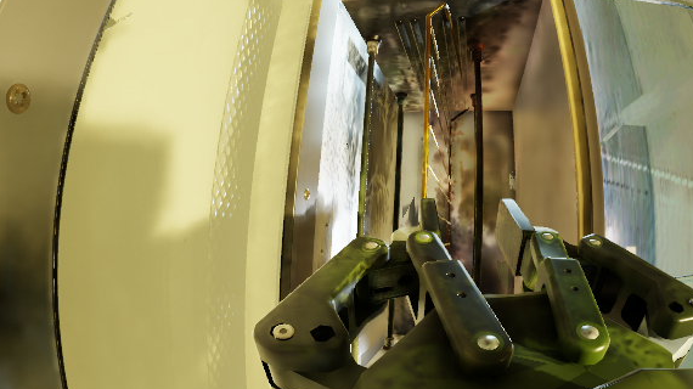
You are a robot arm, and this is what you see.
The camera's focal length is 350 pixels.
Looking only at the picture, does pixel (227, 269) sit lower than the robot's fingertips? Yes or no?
Yes.
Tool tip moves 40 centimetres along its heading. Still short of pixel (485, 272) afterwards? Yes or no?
no
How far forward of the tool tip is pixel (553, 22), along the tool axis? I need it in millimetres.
84 millimetres ahead.
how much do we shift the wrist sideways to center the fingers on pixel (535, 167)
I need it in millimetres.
From here, 100 millimetres to the right.
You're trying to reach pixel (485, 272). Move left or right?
Right!
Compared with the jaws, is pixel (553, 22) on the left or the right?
Right, no doubt.
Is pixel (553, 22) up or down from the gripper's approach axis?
Move up.
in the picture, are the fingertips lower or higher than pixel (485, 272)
The fingertips are higher in the picture.
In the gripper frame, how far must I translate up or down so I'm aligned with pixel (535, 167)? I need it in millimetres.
Shift 21 millimetres down.
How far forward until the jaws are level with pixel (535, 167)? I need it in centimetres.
15.1 centimetres along the approach axis.
